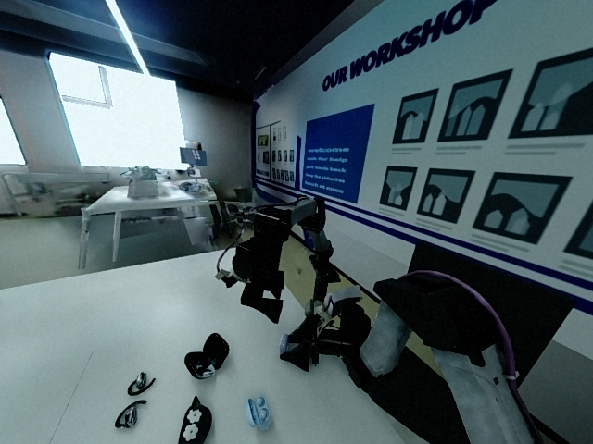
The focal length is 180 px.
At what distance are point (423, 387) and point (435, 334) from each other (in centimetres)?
77.5

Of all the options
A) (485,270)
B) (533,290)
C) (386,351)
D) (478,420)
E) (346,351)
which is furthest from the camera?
(485,270)

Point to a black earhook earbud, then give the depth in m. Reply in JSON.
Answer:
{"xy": [132, 414], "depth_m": 0.357}

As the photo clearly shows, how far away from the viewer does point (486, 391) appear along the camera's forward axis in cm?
20.1

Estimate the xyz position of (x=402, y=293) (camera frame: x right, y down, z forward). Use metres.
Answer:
(0.157, 0.106, 0.269)

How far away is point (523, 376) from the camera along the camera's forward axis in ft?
1.92

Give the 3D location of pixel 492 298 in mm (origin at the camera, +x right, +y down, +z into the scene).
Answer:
(676, 264, 627)

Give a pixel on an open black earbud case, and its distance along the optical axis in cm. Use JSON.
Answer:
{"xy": [196, 367], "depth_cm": 41.8}

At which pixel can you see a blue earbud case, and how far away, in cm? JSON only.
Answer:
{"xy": [253, 414], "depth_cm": 35.6}

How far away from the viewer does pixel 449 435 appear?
1.933 ft

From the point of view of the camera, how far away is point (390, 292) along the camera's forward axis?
11.38 inches

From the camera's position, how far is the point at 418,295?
9.73 inches

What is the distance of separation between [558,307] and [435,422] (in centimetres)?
52.3

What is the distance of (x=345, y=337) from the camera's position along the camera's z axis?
457 mm

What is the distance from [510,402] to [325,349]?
0.32m

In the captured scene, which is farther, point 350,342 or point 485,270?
point 485,270

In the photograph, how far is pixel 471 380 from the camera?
21.1 cm

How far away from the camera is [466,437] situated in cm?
58.8

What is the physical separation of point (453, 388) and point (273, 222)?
371 millimetres

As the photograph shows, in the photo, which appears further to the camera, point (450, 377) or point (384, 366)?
point (384, 366)
